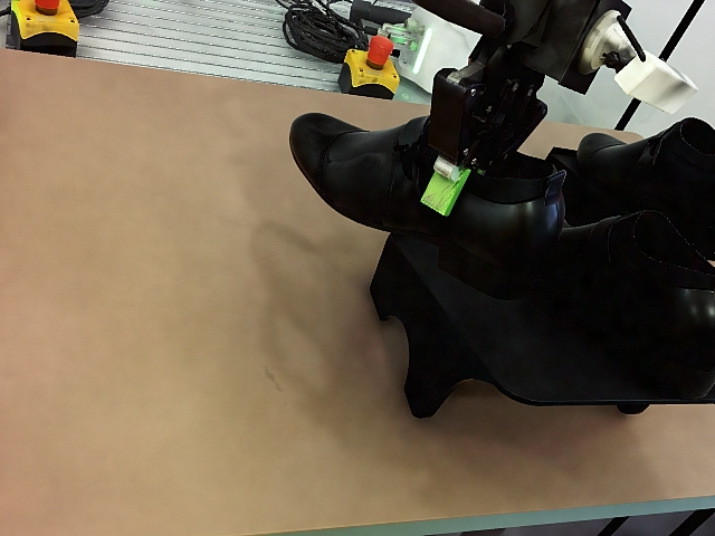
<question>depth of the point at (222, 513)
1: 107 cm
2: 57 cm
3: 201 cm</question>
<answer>2</answer>
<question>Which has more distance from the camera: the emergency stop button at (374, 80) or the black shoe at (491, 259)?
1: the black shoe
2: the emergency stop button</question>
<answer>2</answer>
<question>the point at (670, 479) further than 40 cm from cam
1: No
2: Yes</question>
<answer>2</answer>
